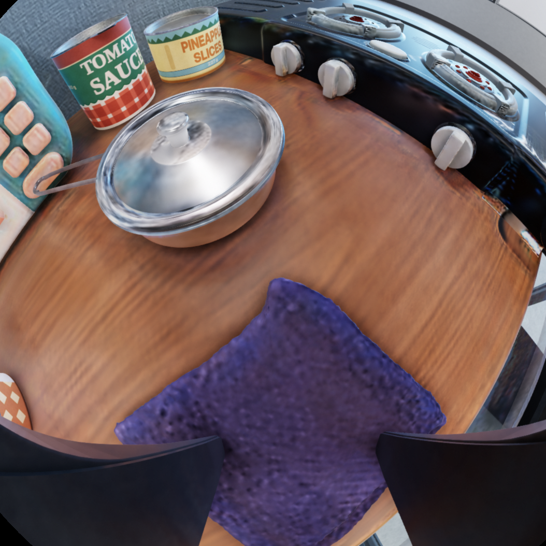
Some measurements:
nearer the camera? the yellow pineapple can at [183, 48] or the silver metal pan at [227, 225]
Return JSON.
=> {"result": "silver metal pan"}
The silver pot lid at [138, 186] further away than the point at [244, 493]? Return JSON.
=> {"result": true}
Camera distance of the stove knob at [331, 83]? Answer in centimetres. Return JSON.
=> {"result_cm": 14}
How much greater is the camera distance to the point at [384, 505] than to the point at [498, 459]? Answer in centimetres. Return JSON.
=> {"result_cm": 6}
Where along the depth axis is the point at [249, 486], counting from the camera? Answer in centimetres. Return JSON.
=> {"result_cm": 8}
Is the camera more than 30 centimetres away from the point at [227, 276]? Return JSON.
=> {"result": false}
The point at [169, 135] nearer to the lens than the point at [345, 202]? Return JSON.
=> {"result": true}
